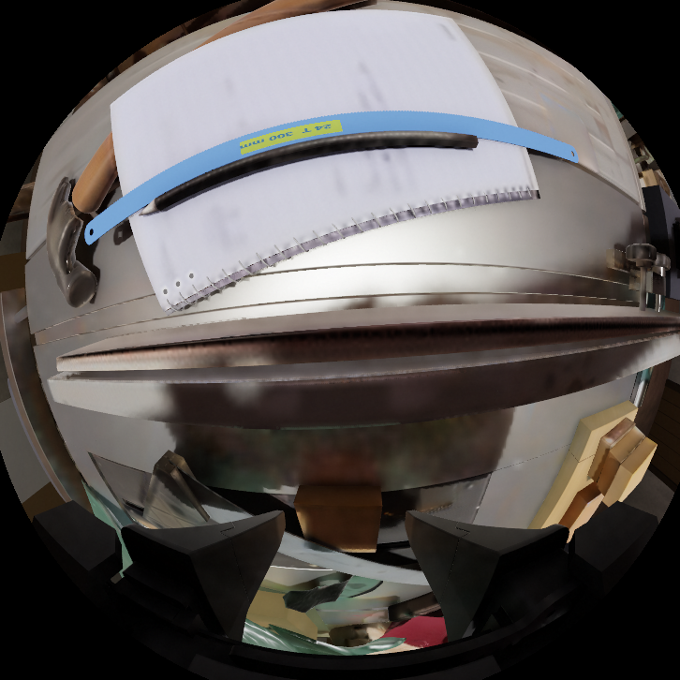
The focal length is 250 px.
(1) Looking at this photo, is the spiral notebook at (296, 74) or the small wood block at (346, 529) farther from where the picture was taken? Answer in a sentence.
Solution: Between the spiral notebook at (296, 74) and the small wood block at (346, 529), the more distant from the lens is the small wood block.
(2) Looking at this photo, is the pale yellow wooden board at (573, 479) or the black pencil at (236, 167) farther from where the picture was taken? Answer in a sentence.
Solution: Between the pale yellow wooden board at (573, 479) and the black pencil at (236, 167), the more distant from the lens is the pale yellow wooden board.
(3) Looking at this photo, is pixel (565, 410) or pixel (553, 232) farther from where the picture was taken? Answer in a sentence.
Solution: Between pixel (565, 410) and pixel (553, 232), the more distant from the lens is pixel (565, 410).
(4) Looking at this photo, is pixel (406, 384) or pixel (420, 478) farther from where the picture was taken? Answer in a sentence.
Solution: Between pixel (406, 384) and pixel (420, 478), the more distant from the lens is pixel (420, 478).
